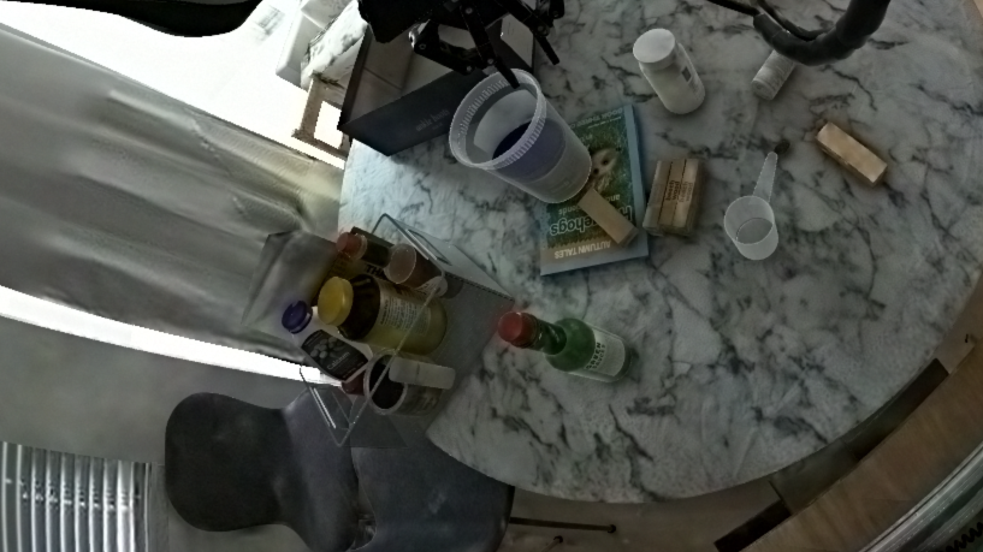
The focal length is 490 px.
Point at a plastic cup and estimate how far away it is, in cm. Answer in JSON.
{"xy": [546, 171], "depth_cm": 50.0}
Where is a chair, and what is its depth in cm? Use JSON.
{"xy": [431, 490], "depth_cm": 101.2}
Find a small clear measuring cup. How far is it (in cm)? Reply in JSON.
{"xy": [754, 211], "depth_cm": 41.3}
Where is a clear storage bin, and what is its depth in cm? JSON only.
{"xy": [444, 337], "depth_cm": 54.5}
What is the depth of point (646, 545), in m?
1.090
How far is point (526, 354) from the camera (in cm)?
56.0
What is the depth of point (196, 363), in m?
1.408
